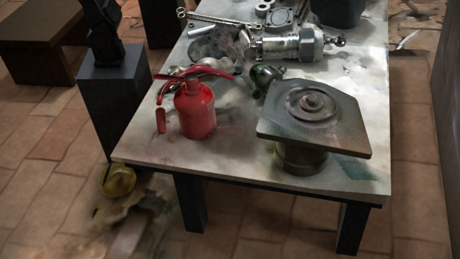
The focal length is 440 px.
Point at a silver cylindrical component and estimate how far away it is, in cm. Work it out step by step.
Pixel: (293, 44)
Edges: (249, 45), (345, 45)
Span in the image = 345 - 249 = 96 px
Real span ≈ 22.5 cm
Depth = focal length · real span / span in the image = 440 · 22.5 / 96 = 103.1 cm
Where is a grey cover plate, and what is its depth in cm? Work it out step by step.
Pixel: (280, 19)
Edges: (265, 19), (292, 19)
Span in the image = 292 - 265 = 27 px
Real span ≈ 7.0 cm
Depth = focal length · real span / span in the image = 440 · 7.0 / 27 = 114.1 cm
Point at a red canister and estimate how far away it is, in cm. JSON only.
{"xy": [196, 119], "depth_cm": 85.3}
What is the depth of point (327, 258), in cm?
100.1
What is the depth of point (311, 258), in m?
1.006
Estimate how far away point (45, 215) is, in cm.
119.4
